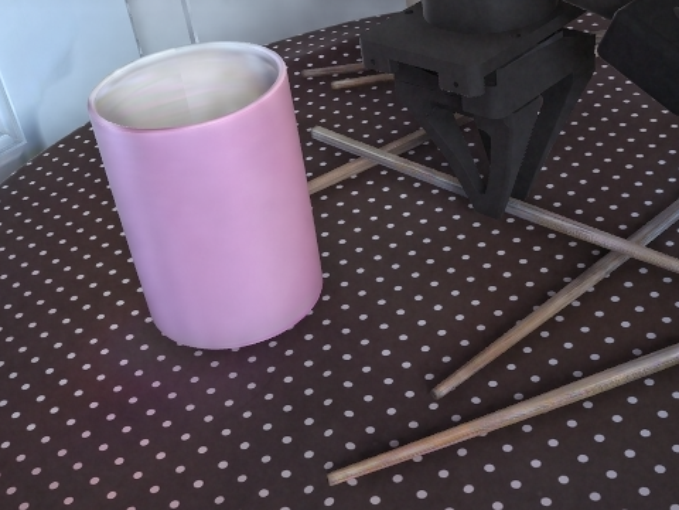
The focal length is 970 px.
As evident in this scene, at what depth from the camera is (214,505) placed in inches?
13.92

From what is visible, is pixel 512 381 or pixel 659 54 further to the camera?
pixel 512 381

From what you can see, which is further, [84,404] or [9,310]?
[9,310]

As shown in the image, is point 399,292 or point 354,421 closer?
point 354,421

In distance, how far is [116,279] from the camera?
0.481m

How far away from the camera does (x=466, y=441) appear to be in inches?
14.23

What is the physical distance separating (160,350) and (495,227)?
0.559 feet

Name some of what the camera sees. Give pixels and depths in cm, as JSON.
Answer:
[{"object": "pink cup", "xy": [219, 186], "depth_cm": 37.9}]

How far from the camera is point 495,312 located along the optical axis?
421 mm

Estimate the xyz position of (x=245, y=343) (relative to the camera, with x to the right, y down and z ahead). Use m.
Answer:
(-0.041, 0.039, 0.424)

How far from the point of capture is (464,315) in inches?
16.64

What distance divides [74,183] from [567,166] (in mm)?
280

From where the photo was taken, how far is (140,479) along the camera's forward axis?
0.369 metres

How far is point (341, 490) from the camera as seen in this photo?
0.348 meters

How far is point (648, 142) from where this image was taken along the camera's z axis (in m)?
0.518

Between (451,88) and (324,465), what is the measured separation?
0.154m

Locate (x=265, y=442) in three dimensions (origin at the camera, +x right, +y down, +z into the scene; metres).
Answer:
(-0.029, 0.072, 0.376)

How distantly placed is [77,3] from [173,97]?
1.084ft
